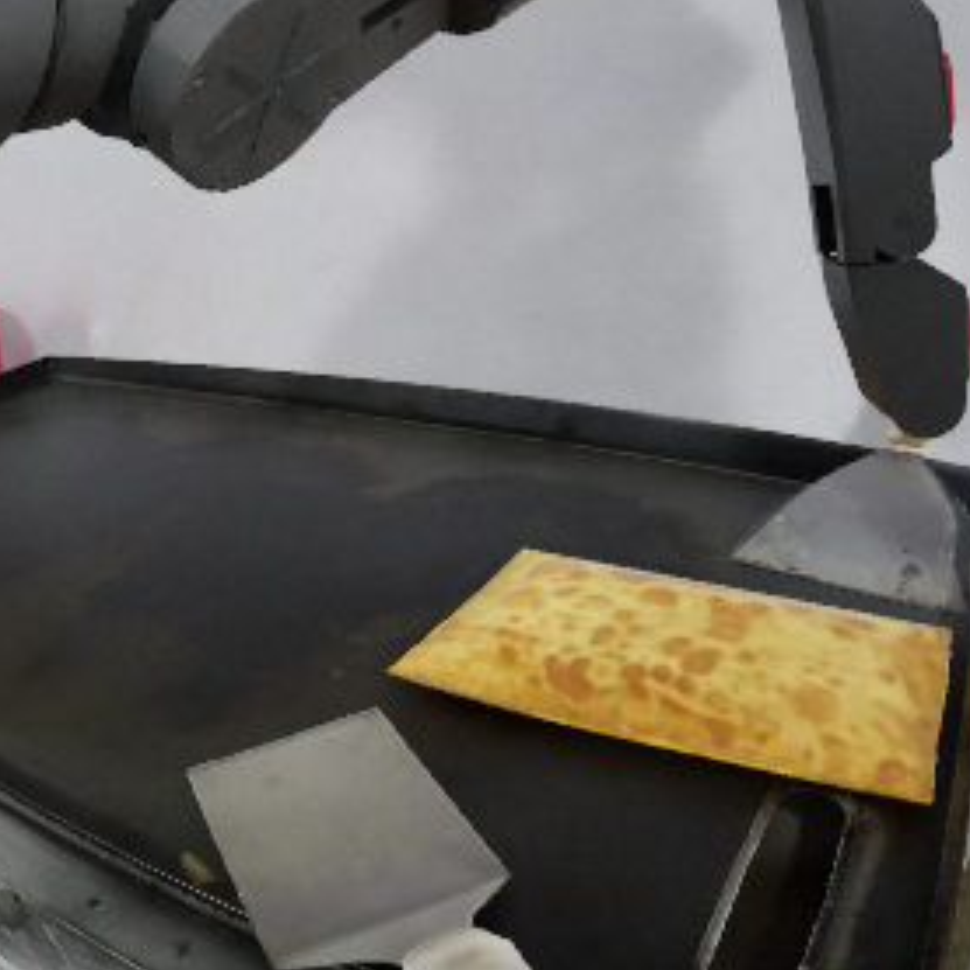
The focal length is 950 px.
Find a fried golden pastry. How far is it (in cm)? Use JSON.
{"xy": [621, 681], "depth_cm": 34.5}
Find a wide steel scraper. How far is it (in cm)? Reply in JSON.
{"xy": [880, 499], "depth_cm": 48.7}
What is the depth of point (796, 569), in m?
0.450
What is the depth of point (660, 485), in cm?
54.9
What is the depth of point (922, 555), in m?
0.448
